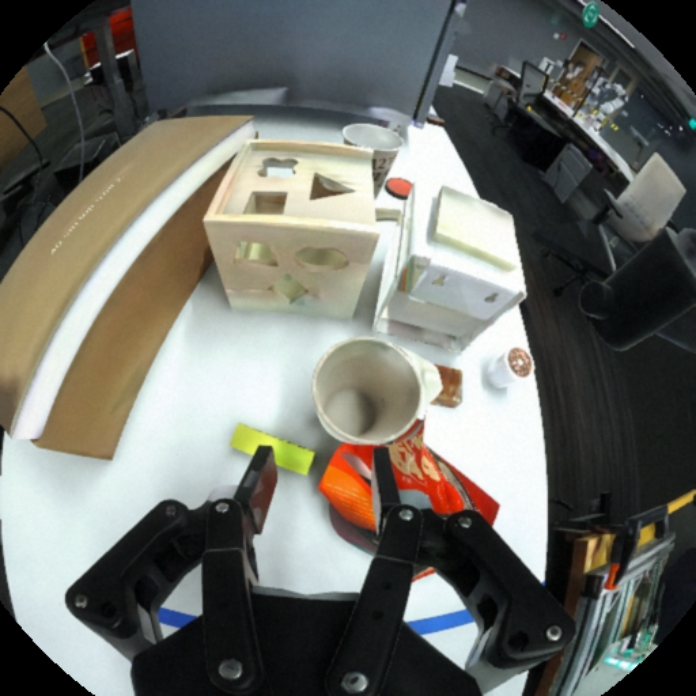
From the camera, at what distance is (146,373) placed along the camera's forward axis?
0.911 ft

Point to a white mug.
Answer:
[351, 401]

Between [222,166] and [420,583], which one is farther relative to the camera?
[222,166]

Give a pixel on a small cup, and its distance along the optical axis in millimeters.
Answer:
(510, 370), 301 millimeters

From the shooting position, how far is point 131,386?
25.4 centimetres

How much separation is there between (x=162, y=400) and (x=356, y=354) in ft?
0.711

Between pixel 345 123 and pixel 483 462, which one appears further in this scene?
pixel 345 123

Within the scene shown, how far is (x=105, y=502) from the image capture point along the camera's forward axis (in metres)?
0.216

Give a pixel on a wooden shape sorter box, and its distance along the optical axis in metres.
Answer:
[305, 272], 0.267 metres

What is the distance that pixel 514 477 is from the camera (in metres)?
0.297

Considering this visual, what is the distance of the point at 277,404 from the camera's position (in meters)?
0.295

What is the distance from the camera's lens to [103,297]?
0.180 meters

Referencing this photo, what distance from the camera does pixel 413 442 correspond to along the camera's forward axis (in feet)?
0.746

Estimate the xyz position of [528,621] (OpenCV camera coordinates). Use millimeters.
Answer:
(44, 67, 40)

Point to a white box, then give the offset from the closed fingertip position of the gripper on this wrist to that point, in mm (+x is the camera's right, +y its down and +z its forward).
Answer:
(460, 294), offset (109, -100, 110)

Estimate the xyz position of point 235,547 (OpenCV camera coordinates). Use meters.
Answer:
(-0.033, 0.058, 0.069)

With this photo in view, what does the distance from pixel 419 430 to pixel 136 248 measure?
0.287 m

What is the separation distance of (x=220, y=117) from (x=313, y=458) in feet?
1.407

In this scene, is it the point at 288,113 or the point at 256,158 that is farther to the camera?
the point at 288,113

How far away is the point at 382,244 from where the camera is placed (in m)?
0.403

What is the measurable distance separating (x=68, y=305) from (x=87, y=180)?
8.98 inches
